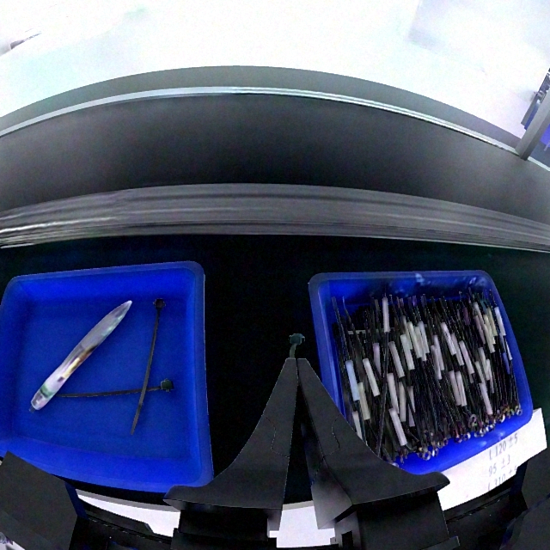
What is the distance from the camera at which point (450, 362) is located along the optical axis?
20.2 centimetres

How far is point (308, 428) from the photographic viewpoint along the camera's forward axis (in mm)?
88

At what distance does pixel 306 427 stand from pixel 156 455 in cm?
14.3

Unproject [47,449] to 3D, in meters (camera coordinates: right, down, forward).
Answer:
(-0.188, 0.144, 0.135)

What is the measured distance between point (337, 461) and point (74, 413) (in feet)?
0.717

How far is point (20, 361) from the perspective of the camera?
0.569 ft

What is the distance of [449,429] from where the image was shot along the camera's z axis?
0.163 metres

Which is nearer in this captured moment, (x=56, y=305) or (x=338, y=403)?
(x=338, y=403)

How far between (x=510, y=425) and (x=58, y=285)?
446 millimetres

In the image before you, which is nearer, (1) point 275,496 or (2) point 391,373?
(1) point 275,496

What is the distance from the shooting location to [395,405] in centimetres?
17.4

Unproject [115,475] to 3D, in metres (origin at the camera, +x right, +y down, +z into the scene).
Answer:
(-0.108, 0.136, 0.125)

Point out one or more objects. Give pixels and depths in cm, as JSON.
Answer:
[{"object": "grey pen", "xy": [76, 354], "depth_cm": 17.8}, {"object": "cable tie", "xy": [160, 307], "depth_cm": 21.8}]

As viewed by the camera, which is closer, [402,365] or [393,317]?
[402,365]

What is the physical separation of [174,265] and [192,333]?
0.060 m

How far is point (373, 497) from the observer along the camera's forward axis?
4.4 centimetres

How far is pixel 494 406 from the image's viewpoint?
6.79 inches

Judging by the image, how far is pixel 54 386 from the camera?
162 millimetres
